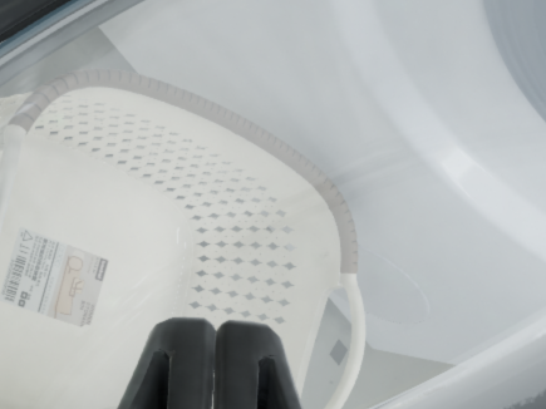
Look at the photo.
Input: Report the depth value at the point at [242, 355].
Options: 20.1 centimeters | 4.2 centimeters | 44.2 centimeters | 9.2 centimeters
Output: 9.2 centimeters
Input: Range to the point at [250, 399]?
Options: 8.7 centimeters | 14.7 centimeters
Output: 8.7 centimeters
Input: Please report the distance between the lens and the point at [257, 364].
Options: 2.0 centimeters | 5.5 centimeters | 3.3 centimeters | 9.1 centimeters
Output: 9.1 centimeters
